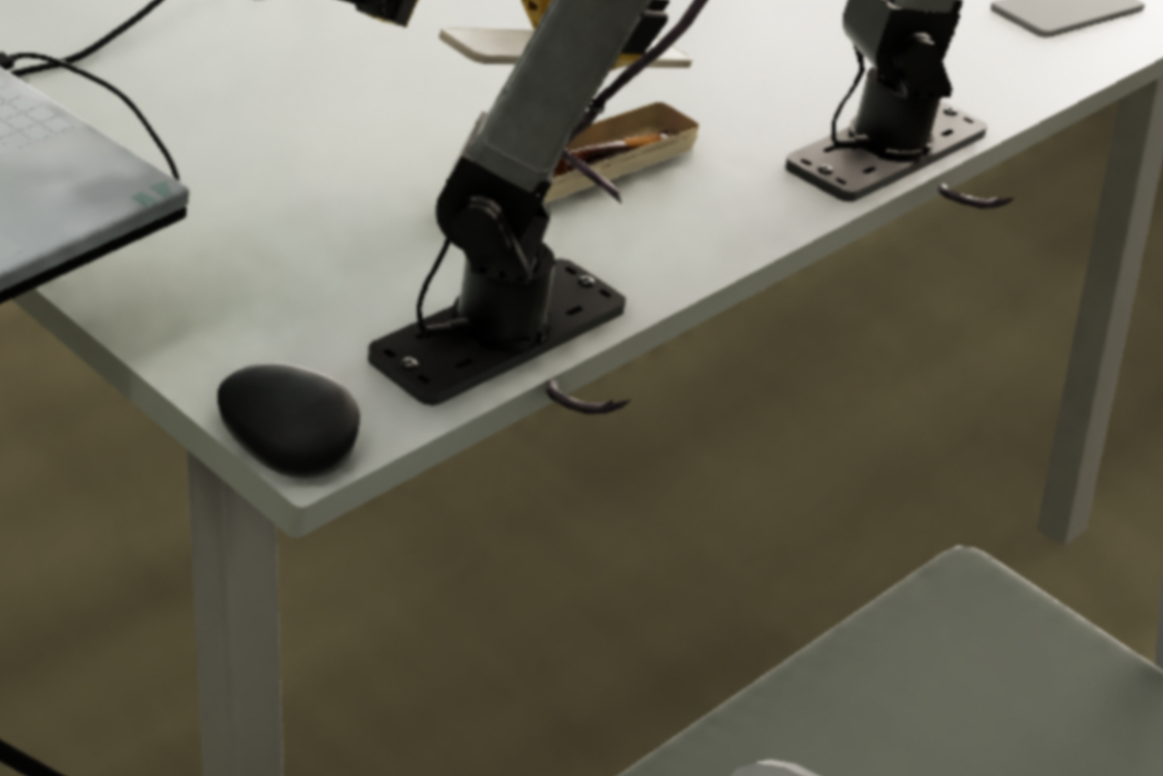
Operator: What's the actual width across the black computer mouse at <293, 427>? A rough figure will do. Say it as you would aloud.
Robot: Ten centimetres.
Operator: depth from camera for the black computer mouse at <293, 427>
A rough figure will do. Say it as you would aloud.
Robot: One hundred twenty-two centimetres.
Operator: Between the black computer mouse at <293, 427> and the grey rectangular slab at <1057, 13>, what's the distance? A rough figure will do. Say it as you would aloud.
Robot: One hundred three centimetres.
